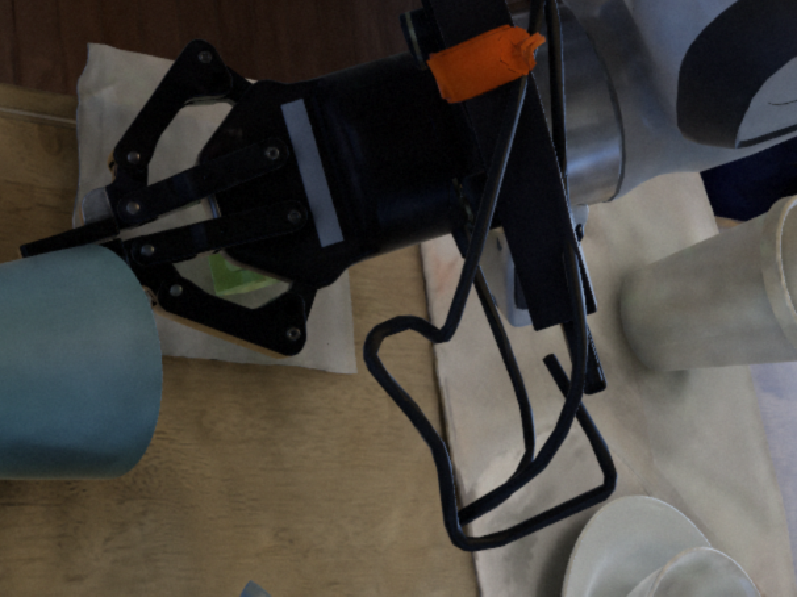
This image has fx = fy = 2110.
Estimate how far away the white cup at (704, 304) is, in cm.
112.3
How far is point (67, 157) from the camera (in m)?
0.881
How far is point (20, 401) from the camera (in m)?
0.734
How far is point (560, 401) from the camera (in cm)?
108.6
